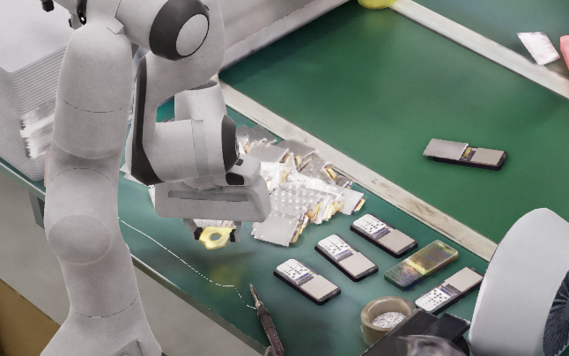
Input: How long would a straight line from the spot at <387, 160> to the white card at <544, 56> be? Use a full sentence.
Output: Taking depth into account, the spot at <387, 160> and the white card at <544, 56> are 0.4 metres apart.
Input: What is the distance between the yellow sponge at <205, 233> and the grey desk fan at <555, 288>, measured point to point? Use a full sentence.
Output: The segment joining the yellow sponge at <205, 233> and the grey desk fan at <555, 288> has a length of 0.7 metres.
Input: Please tell me the depth of the grey desk fan at <555, 288> as seen from the camera. Use a full sentence.
Output: The camera is separated from the grey desk fan at <555, 288> by 3.1 metres.
Input: Please tell me whether the spot at <243, 17> or the spot at <260, 307> is farther from the camera. Use a full sentence.
Output: Measured from the camera, the farther of the spot at <243, 17> and the spot at <260, 307> is the spot at <243, 17>.
Input: So is the soldering iron at <262, 318> further from the camera than 5 metres, would you say? Write 1 for yes and 0 for no.
Output: 0
Input: Where along the depth axis is the phone assembly at <342, 258>, counting from the camera? Use a full sentence.
Output: The depth of the phone assembly at <342, 258> is 3.5 metres.
